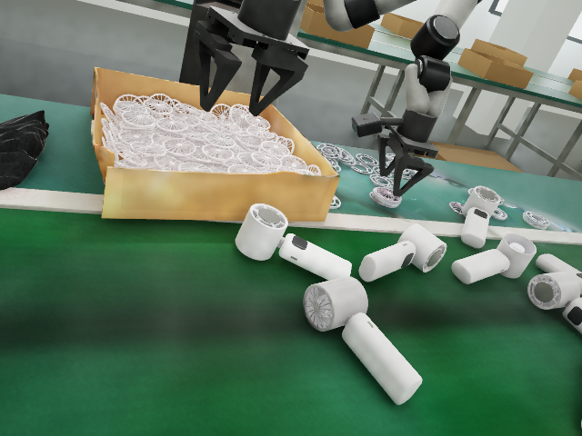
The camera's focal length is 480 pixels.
When the surface at (x=401, y=2) and the surface at (x=203, y=89) are compared by distance to the camera, the closer is the surface at (x=203, y=89).
When the white fan located at (x=373, y=351) and the black bag located at (x=9, y=142) are compared by distance to the camera, the closer is the white fan.
When the surface at (x=465, y=304) and the surface at (x=312, y=373) are compared by distance to the camera, the closer is the surface at (x=312, y=373).
When the surface at (x=510, y=209) and the surface at (x=55, y=272) are compared by distance to the camera, the closer is the surface at (x=55, y=272).
The depth of the surface at (x=163, y=347) is 46.9cm.
As the crow flies, the black bag located at (x=9, y=142) to the surface at (x=401, y=2) is 80.2cm.
The direct distance between the surface at (x=465, y=304) and the white fan located at (x=373, y=351) works out to 25.0cm.
Taking depth into account, the surface at (x=203, y=89) and the surface at (x=55, y=272) are 25.1cm apart.
